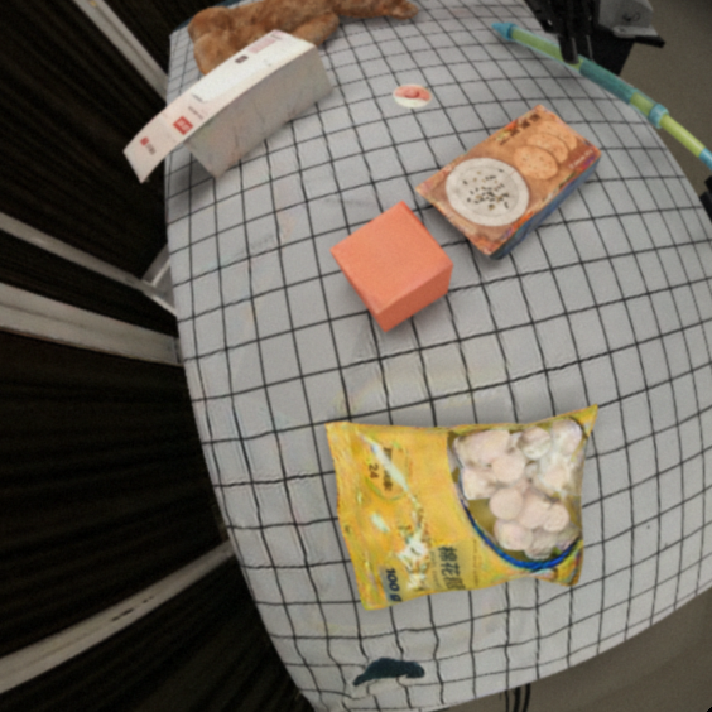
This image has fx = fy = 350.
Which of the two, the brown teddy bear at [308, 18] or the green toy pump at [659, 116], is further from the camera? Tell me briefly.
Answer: The brown teddy bear is farther.
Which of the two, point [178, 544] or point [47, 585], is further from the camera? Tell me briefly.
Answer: Point [178, 544] is farther.
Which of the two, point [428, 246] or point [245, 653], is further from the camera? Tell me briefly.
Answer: Point [245, 653] is farther.
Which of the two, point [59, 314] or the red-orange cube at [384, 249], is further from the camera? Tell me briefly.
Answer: Point [59, 314] is farther.
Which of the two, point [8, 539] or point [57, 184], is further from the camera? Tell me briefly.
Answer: Point [57, 184] is farther.
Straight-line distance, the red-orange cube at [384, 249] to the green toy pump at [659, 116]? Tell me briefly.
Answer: ~36.5 cm
